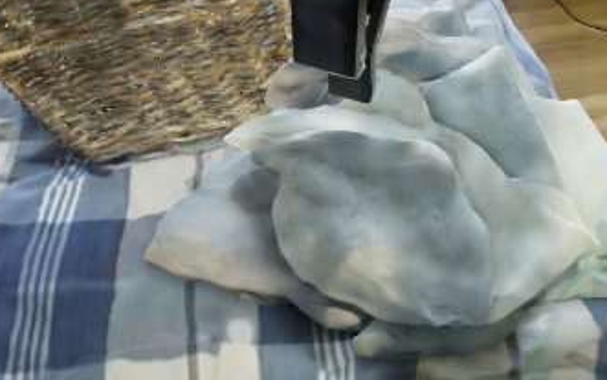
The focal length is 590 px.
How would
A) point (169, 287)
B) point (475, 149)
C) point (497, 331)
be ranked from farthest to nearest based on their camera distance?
point (169, 287), point (497, 331), point (475, 149)

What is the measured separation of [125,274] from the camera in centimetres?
57.1

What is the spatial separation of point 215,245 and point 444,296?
0.216 m

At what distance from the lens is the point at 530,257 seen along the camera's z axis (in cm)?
44.2

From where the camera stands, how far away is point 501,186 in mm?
444

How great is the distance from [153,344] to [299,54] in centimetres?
37.9

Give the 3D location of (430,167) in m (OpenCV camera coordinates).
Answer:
(0.088, -0.016, 0.417)

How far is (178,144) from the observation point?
66.8 centimetres

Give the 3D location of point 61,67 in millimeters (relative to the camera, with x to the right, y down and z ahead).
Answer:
(-229, -116, 536)

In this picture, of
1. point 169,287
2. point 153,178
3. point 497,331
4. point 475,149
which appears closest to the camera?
point 475,149

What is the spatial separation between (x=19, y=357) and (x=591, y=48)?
156.8cm

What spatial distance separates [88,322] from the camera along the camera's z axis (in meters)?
0.544

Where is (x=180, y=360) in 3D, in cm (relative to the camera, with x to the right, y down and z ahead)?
(-10.9, 15.1, 52.2)

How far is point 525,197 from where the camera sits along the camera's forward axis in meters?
0.455

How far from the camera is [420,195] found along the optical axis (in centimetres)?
43.2

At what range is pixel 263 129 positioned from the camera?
0.469m

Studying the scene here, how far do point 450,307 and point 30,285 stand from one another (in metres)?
0.400

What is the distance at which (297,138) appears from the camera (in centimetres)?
45.0

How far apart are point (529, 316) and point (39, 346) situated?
0.434 m

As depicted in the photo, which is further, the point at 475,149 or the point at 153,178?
the point at 153,178

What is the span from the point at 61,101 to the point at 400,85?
34.2cm

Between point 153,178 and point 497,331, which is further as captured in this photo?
point 153,178
